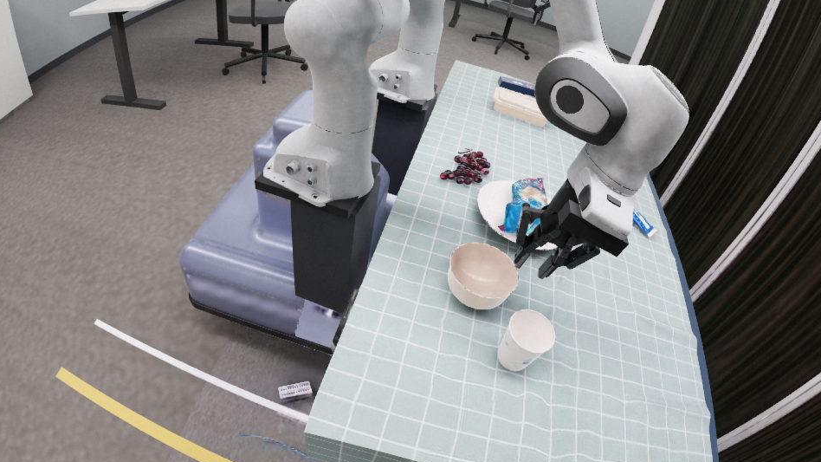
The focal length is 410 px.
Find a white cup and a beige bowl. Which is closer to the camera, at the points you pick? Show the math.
White cup: pixel (535, 333), depth ≈ 59.5 cm
Beige bowl: pixel (488, 270), depth ≈ 69.8 cm
Compare the depths: 59.5 < 69.8
Closer: white cup
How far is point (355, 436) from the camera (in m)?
0.511
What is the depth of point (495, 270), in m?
0.692
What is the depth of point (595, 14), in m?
0.404
